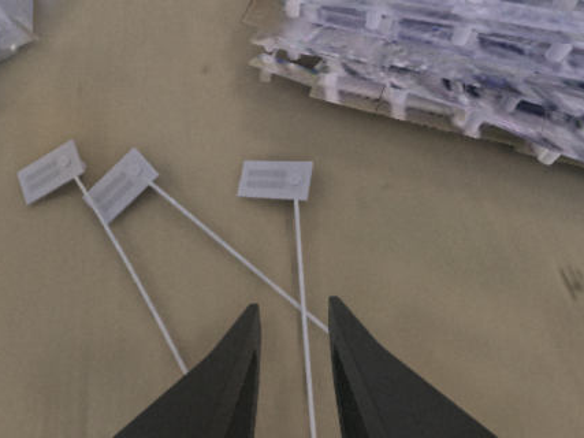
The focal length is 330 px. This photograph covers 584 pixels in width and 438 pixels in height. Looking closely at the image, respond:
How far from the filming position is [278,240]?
6.45 inches

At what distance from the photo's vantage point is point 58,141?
0.19 m

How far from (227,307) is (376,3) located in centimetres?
15.0

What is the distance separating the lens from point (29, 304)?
0.15m

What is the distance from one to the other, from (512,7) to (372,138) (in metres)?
0.08

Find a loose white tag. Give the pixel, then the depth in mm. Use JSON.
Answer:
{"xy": [276, 185], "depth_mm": 166}

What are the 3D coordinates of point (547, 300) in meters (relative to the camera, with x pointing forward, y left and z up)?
(0.151, -0.115, -0.037)

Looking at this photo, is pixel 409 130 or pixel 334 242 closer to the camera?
pixel 334 242

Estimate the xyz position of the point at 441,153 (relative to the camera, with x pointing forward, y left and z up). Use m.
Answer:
(0.181, -0.081, 0.035)

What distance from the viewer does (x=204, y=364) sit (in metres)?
0.07

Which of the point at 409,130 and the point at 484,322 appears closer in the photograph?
the point at 484,322

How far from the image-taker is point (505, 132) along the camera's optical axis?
6.88 inches

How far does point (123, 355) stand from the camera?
14.5 cm

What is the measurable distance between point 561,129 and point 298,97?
13.2 centimetres

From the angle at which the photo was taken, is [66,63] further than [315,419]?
Yes

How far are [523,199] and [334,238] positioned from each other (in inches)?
3.86

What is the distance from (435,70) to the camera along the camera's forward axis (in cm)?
15.8

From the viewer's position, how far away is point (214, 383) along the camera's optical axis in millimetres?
65
